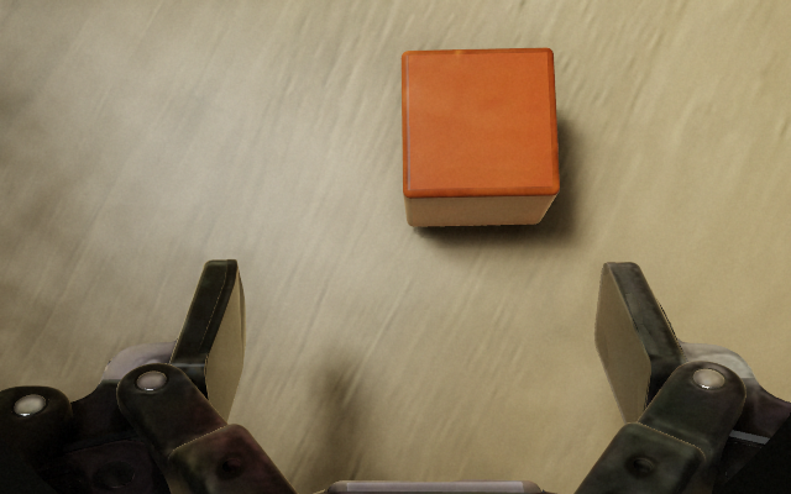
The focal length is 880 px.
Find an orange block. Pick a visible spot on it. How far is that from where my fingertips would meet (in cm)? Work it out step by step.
Where the fingertips would meet: at (421, 273), depth ≈ 19.9 cm
Orange block: at (477, 122), depth ≈ 22.1 cm
Forward = object depth - fingertip depth = 22.1 - 19.9 = 2.2 cm
Right of the fingertips ≈ 1.5 cm
Down from the fingertips ≈ -3.7 cm
Total distance = √(forward² + right² + down²) = √(2.2² + 1.5² + (-3.7)²) = 4.6 cm
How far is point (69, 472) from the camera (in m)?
0.141
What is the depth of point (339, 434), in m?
0.249
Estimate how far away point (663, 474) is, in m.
0.120
